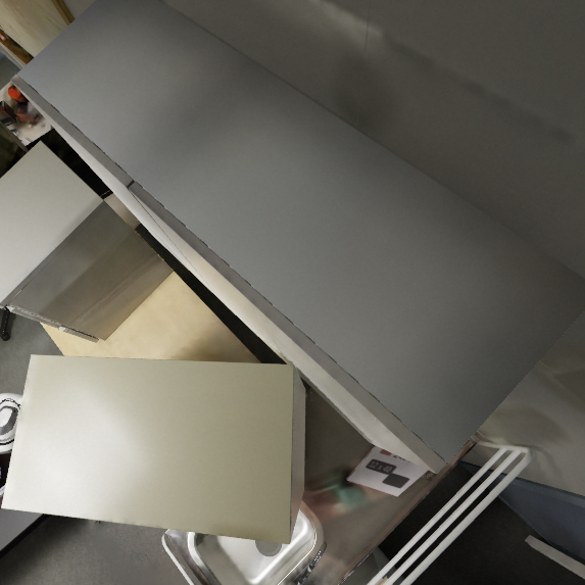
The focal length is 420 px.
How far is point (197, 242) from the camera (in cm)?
65.0
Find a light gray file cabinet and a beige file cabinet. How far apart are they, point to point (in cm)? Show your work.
Light gray file cabinet: at (67, 244), depth ~ 137.7 cm
Beige file cabinet: at (168, 440), depth ~ 101.3 cm
Gap in the image plane ~ 63.9 cm
Depth gap = 137.7 - 101.3 = 36.4 cm
Total distance = sqrt(gap in the image plane**2 + depth gap**2) = sqrt(63.9**2 + 36.4**2) = 73.5 cm
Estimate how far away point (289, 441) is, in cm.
95.9
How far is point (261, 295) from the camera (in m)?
0.607
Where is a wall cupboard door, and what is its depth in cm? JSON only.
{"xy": [109, 172], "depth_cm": 72.0}
